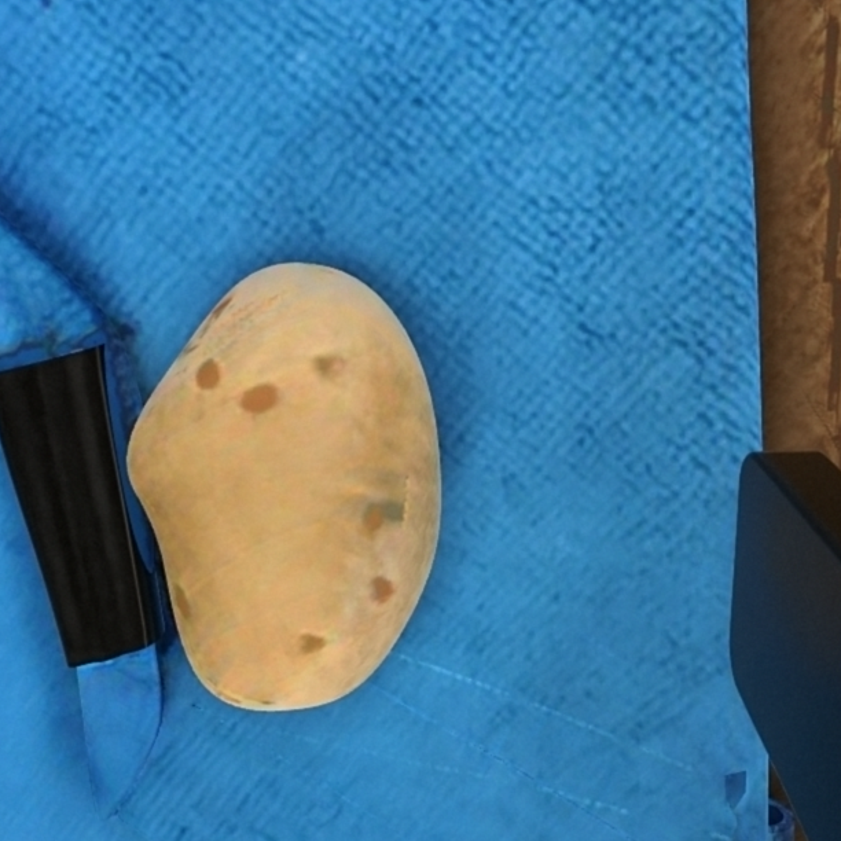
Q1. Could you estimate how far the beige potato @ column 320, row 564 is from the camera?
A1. About 0.111 m.

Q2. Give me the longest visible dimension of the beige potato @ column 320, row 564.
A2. I'd say 0.054 m.

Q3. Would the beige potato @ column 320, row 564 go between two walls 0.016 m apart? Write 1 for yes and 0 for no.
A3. 0

